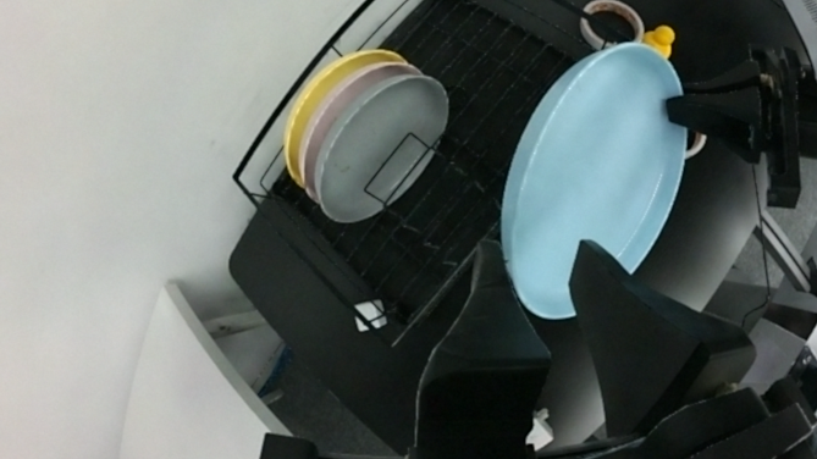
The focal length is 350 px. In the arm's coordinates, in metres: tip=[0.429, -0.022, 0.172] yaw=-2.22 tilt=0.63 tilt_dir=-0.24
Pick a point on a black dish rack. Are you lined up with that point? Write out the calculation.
Black dish rack: at (459, 188)
Where the gripper would land if lowered straight down: (529, 259)
Error right in the picture ~ -0.082 m
Error up in the picture ~ 0.081 m
Picture right, in the arm's axes = (cos(yaw), sin(yaw)) = (cos(-2.22), sin(-2.22)) = (-0.605, -0.797)
Picture up, in the arm's axes = (-sin(yaw), cos(yaw)) = (0.797, -0.605)
Move = error right * picture right + error up * picture up = -0.082 * (-0.605, -0.797) + 0.081 * (0.797, -0.605) = (0.114, 0.016) m
Target = tip + move = (0.429, -0.022) + (0.114, 0.016) = (0.543, -0.006) m
Distance to move = sqrt(0.114**2 + 0.016**2) = 0.115 m
Lined up (within 0.02 m)? 0.115 >= 0.02, so no
